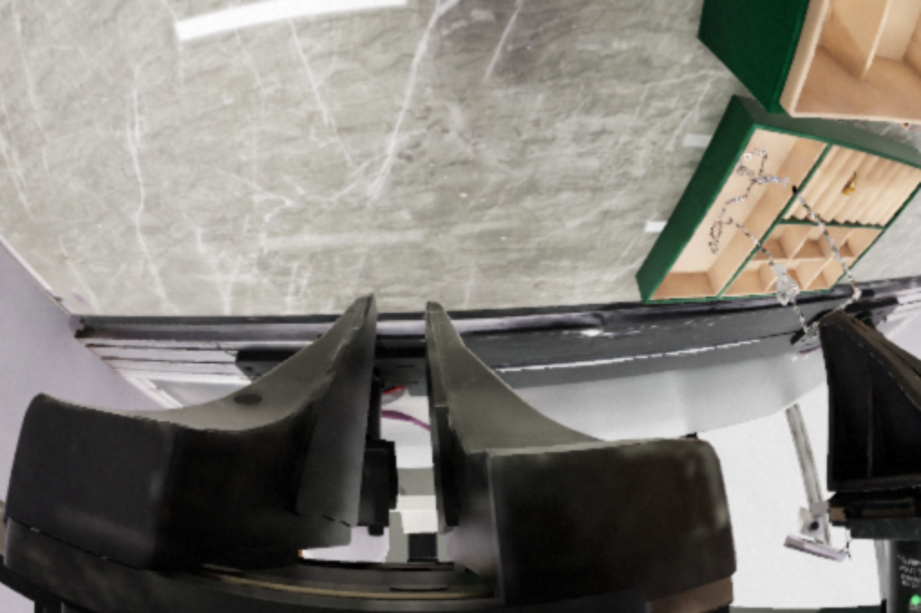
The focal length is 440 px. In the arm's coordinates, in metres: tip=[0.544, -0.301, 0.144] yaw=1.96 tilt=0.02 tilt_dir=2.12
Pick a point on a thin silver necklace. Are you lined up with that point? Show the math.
Thin silver necklace: at (789, 295)
Where the gripper would land: (401, 125)
Error right in the image ≈ 0.188 m
Error up in the image ≈ -0.022 m
Image right, in the arm's axes = (cos(yaw), sin(yaw)) = (cos(1.96), sin(1.96)) = (-0.379, 0.925)
Image up, in the arm's axes = (-sin(yaw), cos(yaw)) = (-0.925, -0.379)
Move = error right · image right + error up · image up = 0.188 · (-0.379, 0.925) + (-0.022) · (-0.925, -0.379) = (-0.051, 0.182) m
New position = tip + move = (0.544, -0.301) + (-0.051, 0.182) = (0.493, -0.119) m
Length of the move = √((-0.051)² + 0.182²) = 0.189 m
Lined up (within 0.02 m)? 0.189 ≥ 0.02, so no
